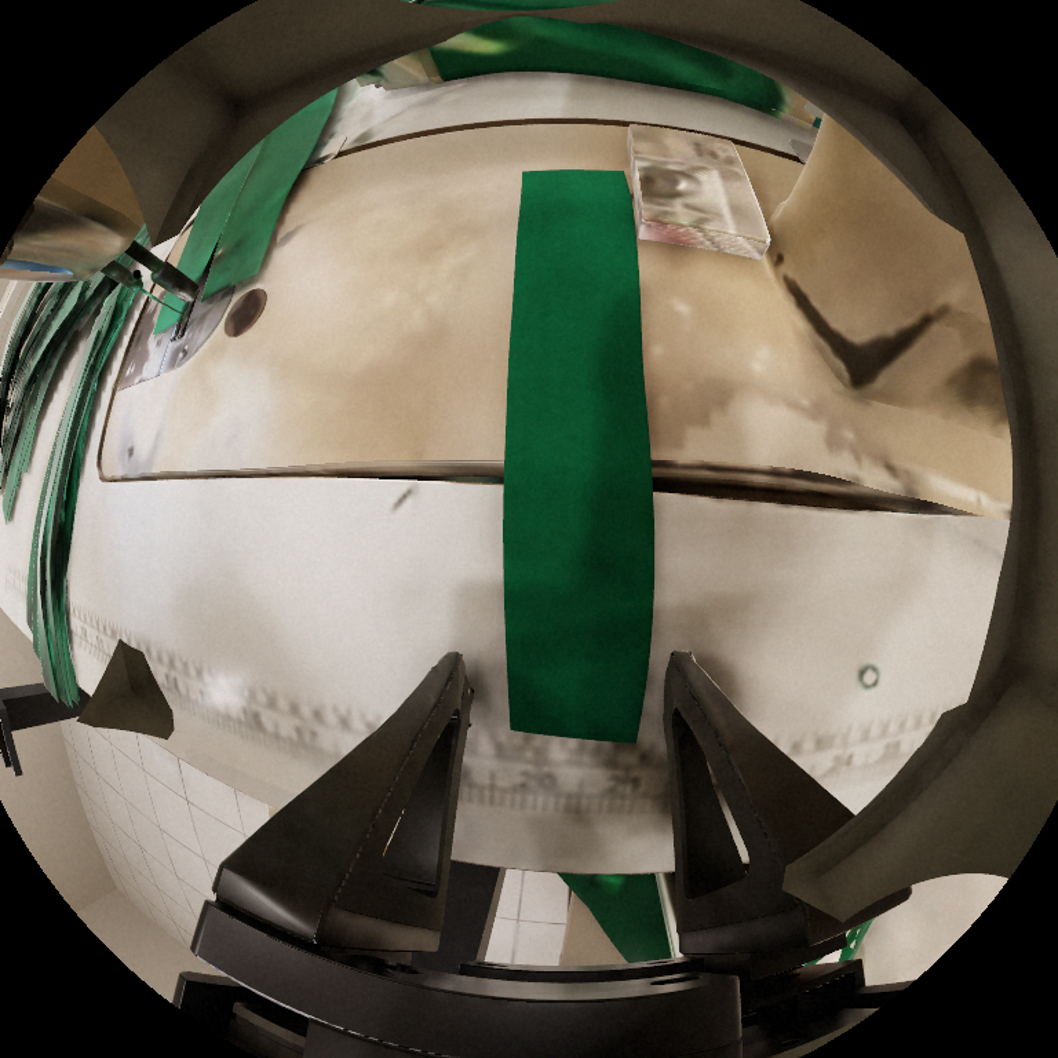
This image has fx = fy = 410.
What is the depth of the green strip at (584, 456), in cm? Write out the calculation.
True size ≈ 3.9 cm
Edge pixels: (504, 456), (649, 456)
Apparent size = 649 - 504 = 145 px
Distance from the camera = focal length × true size / apparent size = 410 × 3.9 / 145 = 11.0 cm
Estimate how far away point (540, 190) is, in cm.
11.9
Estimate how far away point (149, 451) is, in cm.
12.8
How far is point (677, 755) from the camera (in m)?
0.082
